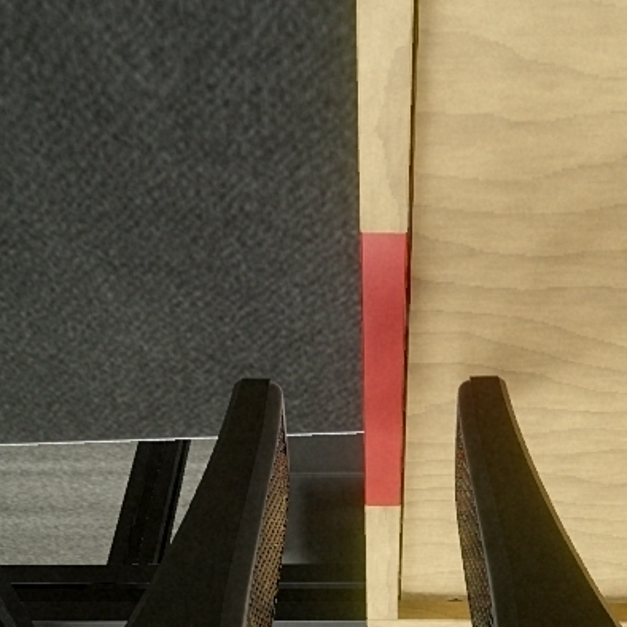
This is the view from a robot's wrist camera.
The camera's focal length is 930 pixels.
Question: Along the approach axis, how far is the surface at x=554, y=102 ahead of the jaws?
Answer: 1.1 cm

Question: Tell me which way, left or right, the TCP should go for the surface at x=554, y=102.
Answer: Right

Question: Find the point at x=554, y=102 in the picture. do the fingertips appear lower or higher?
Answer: Lower

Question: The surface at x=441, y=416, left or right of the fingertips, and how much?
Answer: Right by 1.1 cm

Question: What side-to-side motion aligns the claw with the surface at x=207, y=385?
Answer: Left by 5.1 cm

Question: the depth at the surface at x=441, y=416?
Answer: 15.1 cm

